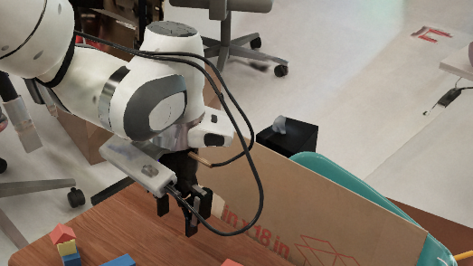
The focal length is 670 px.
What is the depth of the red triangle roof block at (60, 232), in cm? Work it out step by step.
Physical span: about 4.0 cm
Edge pixels: (49, 236), (72, 229)
Apparent span = sqrt((72 - 49)^2 + (236 - 229)^2) = 24 px
Distance from the camera = focal length * physical span / apparent span = 670 * 4.0 / 24 = 111.7 cm
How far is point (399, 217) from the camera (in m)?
1.029
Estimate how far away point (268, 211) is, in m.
1.214
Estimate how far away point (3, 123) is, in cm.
200.0
